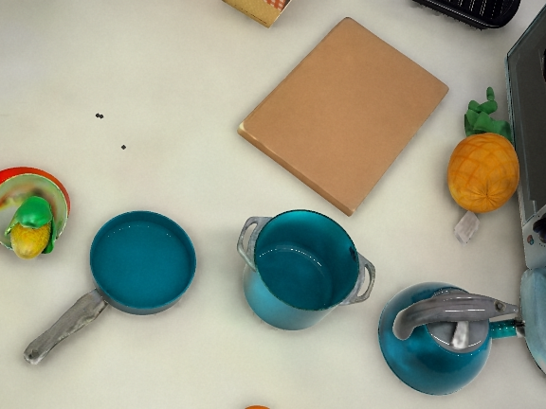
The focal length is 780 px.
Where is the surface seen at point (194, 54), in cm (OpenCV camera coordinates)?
(-10.0, -19.3, 99.9)

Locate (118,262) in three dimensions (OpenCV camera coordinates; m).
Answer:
(-0.168, 0.063, 0.845)

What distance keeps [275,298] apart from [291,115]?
0.279 metres

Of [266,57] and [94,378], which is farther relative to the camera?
[266,57]

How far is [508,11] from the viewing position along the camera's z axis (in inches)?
44.26

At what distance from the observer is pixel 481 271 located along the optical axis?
95.3cm

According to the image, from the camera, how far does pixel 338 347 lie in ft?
2.834

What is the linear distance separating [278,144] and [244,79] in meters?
0.111

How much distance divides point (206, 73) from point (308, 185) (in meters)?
0.197

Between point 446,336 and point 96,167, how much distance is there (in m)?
0.431

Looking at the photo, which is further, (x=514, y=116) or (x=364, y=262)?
(x=514, y=116)

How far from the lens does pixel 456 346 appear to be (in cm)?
81.2

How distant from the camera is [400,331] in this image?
32.47 inches

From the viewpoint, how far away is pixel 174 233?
2.850 feet

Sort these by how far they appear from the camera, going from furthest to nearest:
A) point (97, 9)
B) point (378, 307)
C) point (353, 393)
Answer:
point (97, 9) > point (378, 307) > point (353, 393)

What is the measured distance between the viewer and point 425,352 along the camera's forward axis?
82.3cm

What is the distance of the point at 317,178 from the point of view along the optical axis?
0.937m

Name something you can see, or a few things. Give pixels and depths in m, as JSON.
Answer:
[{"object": "teal kettle", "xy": [417, 350], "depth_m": 0.827}, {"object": "orange plush", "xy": [487, 168], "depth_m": 0.928}, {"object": "brown cutting board", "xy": [353, 112], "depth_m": 0.996}, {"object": "teal pot", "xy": [289, 272], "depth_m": 0.889}, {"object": "teal frying pan", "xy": [161, 273], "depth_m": 0.851}]
